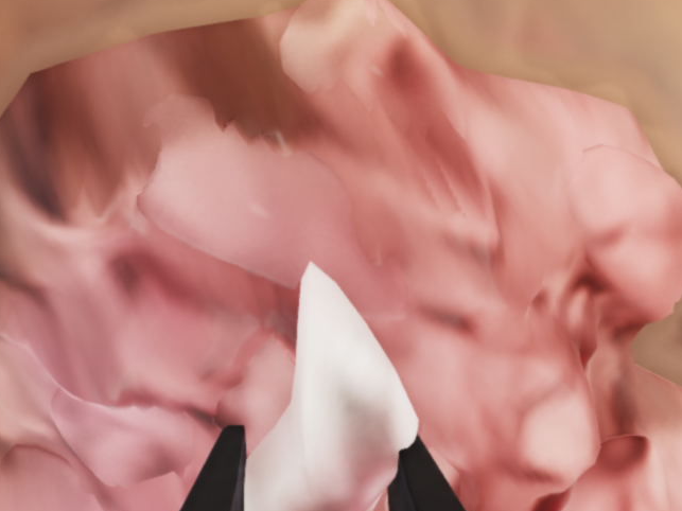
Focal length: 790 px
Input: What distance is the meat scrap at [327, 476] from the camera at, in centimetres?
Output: 12.0
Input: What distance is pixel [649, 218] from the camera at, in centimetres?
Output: 17.1
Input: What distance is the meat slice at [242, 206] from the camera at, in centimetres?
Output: 15.7
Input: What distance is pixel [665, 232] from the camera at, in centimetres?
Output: 17.2
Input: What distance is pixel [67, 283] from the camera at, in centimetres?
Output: 16.6
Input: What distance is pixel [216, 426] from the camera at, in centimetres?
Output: 16.1
